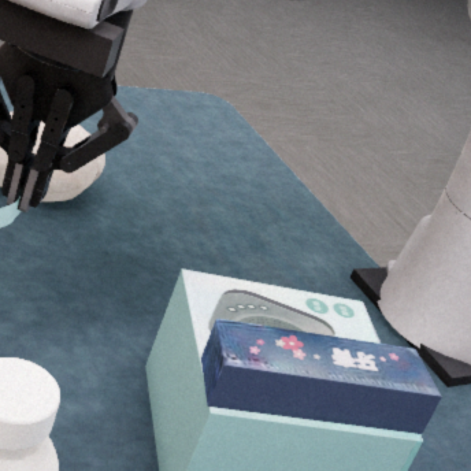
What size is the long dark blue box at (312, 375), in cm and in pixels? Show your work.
True span ≈ 16.8 cm
Edges: (201, 361), (439, 392)
Apparent span = √((439 − 201)² + (392 − 361)²) = 240 px
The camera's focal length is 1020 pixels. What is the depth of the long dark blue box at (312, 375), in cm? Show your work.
Distance from the camera = focal length × true span / apparent span = 1020 × 16.8 / 240 = 71.4 cm
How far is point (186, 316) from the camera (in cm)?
76.1
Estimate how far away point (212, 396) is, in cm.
66.6
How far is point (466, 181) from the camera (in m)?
0.968
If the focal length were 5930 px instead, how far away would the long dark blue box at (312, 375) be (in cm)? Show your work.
Distance from the camera = focal length × true span / apparent span = 5930 × 16.8 / 240 = 415.1 cm
